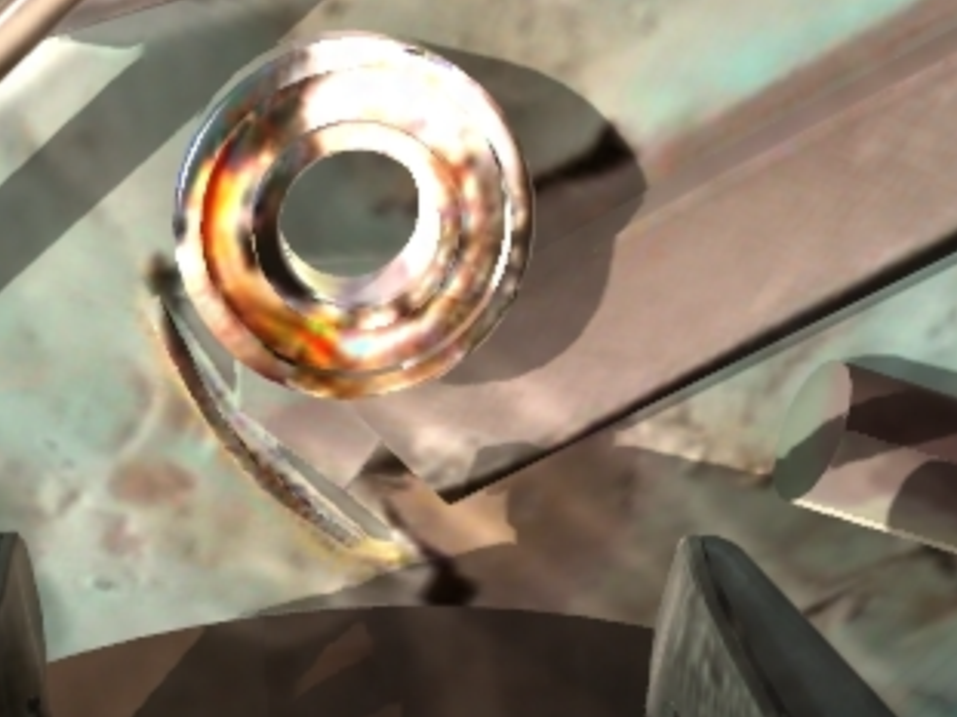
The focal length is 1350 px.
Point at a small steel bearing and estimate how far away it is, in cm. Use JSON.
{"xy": [404, 327], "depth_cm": 12.8}
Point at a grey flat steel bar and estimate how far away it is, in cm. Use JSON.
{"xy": [933, 158], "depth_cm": 13.3}
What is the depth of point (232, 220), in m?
0.124
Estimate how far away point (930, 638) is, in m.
0.176
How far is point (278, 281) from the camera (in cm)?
12.5
